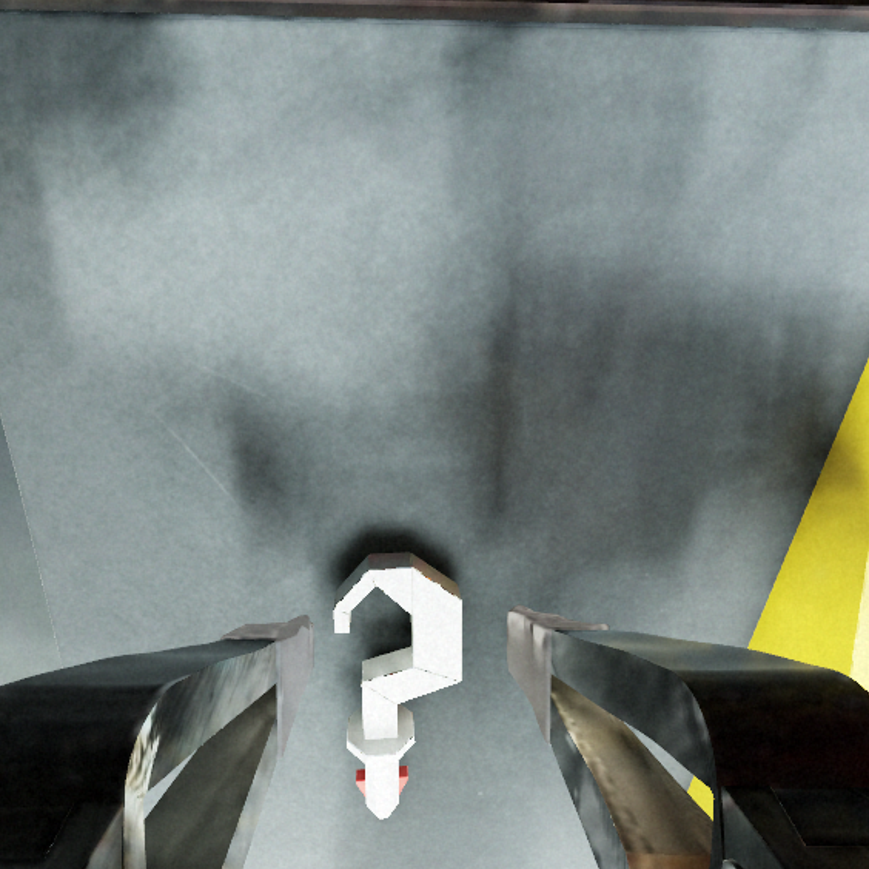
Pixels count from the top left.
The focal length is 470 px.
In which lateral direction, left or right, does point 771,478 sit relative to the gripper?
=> Right
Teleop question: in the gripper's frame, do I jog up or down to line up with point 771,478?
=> Up
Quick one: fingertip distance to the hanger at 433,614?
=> ~0.9 centimetres
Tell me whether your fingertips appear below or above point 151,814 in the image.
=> Above
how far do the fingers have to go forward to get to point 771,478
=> ~0.8 centimetres
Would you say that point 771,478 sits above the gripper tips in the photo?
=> Yes
